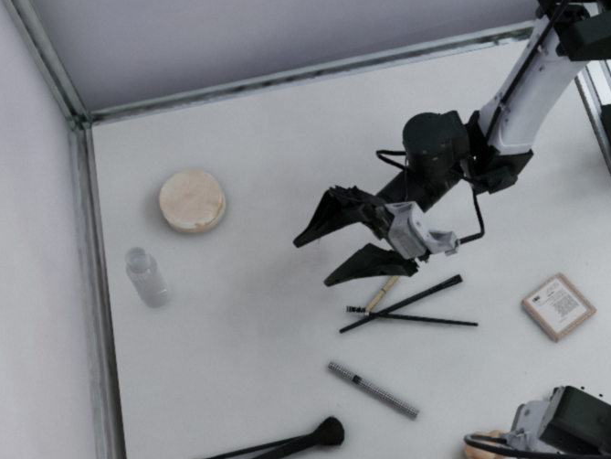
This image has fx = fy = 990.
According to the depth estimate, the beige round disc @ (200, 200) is 4.5ft from the camera.
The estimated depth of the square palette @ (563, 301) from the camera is 4.2ft.
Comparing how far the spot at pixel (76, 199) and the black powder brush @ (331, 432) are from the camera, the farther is the spot at pixel (76, 199).
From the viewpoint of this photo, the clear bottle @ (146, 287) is 4.2ft away.
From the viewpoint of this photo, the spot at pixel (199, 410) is 4.1ft away.
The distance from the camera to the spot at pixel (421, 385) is 4.1ft.
